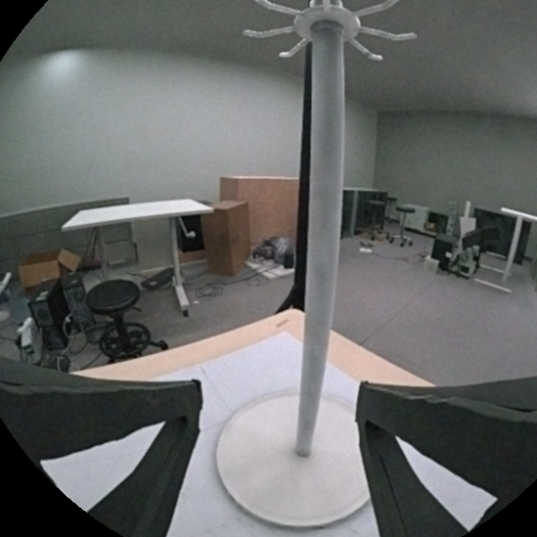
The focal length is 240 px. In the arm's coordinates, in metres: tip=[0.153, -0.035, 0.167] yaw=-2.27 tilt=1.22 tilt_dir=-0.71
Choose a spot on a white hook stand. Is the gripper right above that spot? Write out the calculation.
White hook stand: at (309, 442)
Spot straight below the gripper: (277, 514)
Offset right in the image ≈ 0.033 m
Offset up in the image ≈ 0.081 m
Image right, in the arm's axes = (cos(yaw), sin(yaw)) = (cos(-2.27), sin(-2.27)) = (-0.644, -0.765)
Image up, in the arm's axes = (-sin(yaw), cos(yaw)) = (0.765, -0.644)
Move = offset right × image right + offset up × image up = 0.033 × (-0.644, -0.765) + 0.081 × (0.765, -0.644) = (0.041, -0.077) m
New position = tip + move = (0.153, -0.035) + (0.041, -0.077) = (0.194, -0.112) m
Distance to move = √(0.041² + (-0.077)²) = 0.087 m
Lined up (within 0.02 m)? 0.087 ≥ 0.02, so no
